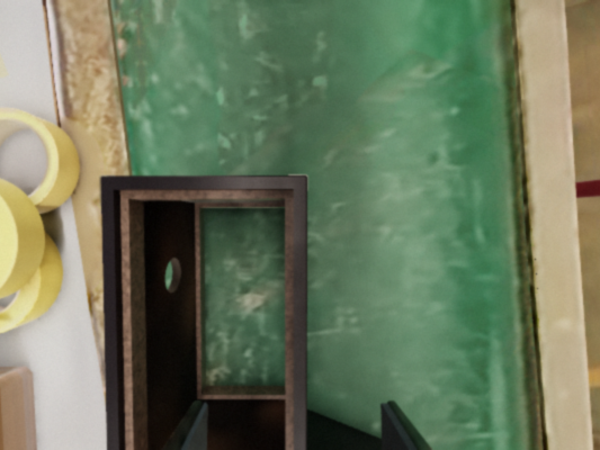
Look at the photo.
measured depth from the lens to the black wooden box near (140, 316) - 138 millimeters
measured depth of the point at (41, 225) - 211 millimeters
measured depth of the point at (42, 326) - 239 millimeters
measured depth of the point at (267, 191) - 132 millimeters
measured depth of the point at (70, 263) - 239 millimeters
